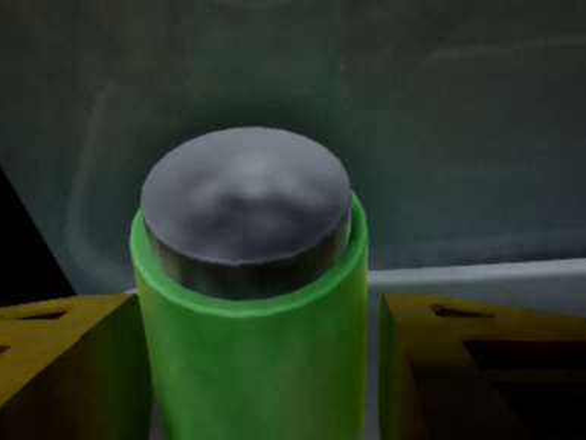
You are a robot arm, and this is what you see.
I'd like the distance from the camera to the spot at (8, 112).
82 mm from the camera.
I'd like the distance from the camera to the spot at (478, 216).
95 mm from the camera.
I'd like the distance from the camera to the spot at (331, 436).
71 mm from the camera.
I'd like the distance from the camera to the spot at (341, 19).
74 mm from the camera.
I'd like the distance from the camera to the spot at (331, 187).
62 mm from the camera.
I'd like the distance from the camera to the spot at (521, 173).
90 mm from the camera.
